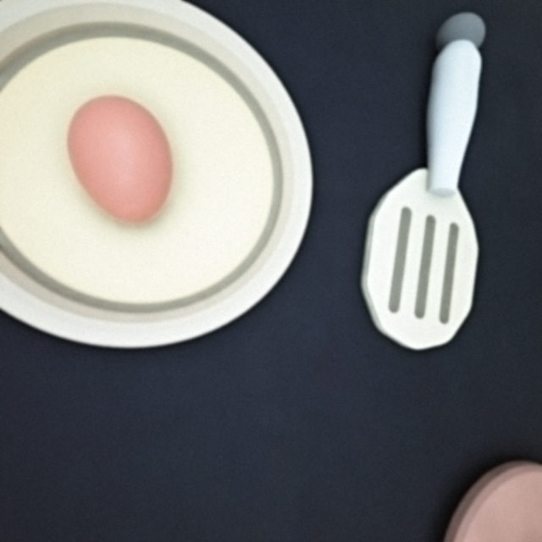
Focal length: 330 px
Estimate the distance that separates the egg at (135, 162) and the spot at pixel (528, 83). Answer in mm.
242 millimeters.

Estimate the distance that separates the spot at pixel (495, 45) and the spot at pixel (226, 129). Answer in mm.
183 millimeters.

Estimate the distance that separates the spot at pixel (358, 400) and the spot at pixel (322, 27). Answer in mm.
178 millimeters.

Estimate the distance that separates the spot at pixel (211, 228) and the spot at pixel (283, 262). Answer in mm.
31 millimeters.

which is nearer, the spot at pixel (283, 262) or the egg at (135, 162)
The egg at (135, 162).

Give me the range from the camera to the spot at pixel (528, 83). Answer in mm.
204 millimeters.

